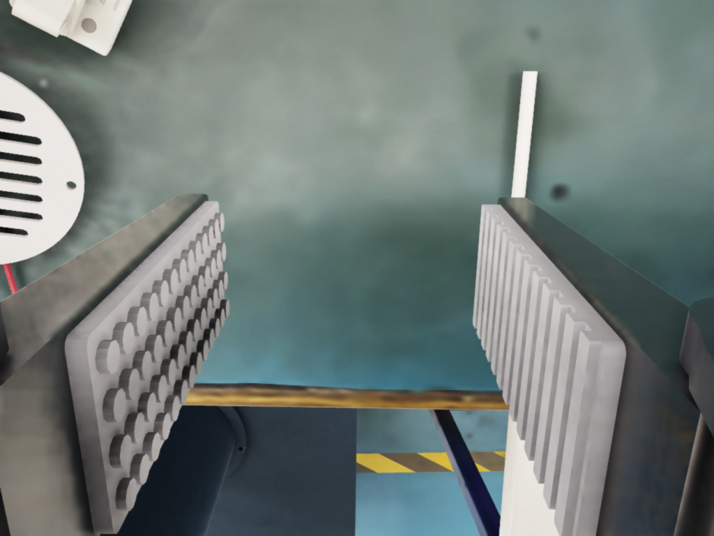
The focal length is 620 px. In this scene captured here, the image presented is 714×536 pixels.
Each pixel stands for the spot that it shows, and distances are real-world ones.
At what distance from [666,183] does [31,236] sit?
0.845 feet

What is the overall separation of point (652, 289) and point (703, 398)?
0.083ft

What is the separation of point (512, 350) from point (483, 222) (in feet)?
0.089

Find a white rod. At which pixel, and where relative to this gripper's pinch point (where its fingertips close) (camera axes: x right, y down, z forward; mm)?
(520,181), offset (66, -34, 140)

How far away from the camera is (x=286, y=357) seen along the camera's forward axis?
0.921ft

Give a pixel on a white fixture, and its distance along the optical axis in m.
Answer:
(52, 210), 0.247 m

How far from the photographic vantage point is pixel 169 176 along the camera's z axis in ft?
0.835

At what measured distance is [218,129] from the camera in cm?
24.8

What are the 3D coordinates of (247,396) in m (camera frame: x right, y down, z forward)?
(-0.051, 0.059, 0.289)

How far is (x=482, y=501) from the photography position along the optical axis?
82.2cm

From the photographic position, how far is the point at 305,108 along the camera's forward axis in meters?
0.245

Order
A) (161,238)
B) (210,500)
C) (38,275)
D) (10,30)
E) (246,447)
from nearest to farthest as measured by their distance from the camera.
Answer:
(161,238) < (10,30) < (38,275) < (210,500) < (246,447)

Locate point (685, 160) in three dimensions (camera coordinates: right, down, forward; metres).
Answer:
(0.132, -0.043, 0.250)

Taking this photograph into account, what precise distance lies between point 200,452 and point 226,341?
0.616m

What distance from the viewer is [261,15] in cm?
23.4

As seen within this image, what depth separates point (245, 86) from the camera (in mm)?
243

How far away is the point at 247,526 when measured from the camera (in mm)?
1029

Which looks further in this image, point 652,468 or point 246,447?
point 246,447

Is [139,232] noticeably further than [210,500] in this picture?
No
